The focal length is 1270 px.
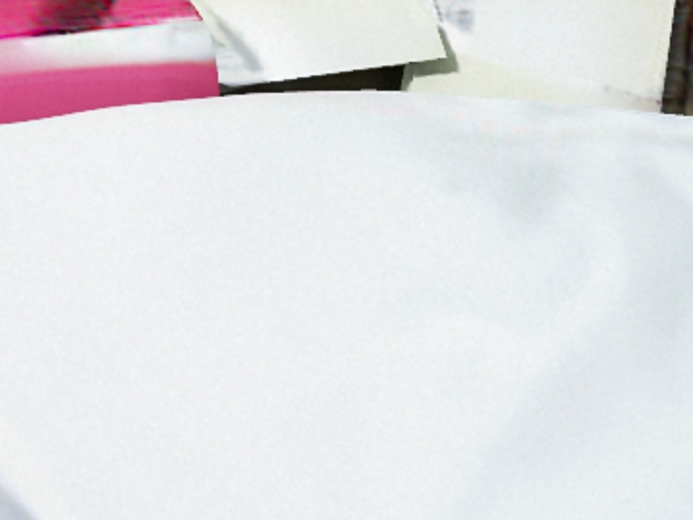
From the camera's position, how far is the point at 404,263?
188 mm

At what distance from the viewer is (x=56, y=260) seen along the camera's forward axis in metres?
0.19

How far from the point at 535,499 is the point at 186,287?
0.195ft

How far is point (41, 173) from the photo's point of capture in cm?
19.8

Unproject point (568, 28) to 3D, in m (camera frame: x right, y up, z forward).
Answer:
(0.046, 0.048, 0.258)

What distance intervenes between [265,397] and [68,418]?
0.03 m

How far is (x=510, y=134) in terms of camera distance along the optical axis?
19.2cm

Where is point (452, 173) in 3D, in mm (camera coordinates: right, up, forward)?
(16, 13, 192)

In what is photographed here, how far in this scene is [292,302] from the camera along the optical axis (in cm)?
18.8

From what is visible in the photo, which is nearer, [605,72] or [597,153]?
[597,153]

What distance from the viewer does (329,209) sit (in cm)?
19.1

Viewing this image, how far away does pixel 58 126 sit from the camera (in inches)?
7.87

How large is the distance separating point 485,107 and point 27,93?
0.266 ft

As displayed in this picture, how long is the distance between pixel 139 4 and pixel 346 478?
9.5cm

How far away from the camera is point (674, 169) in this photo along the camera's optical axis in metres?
0.19

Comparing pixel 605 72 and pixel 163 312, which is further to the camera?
pixel 605 72

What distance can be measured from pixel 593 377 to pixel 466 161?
37mm

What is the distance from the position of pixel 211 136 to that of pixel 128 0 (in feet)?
0.14

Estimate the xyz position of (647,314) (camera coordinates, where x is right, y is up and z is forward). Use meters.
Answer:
(0.044, -0.008, 0.185)

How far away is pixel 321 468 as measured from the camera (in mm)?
183

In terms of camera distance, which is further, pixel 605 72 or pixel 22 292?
pixel 605 72
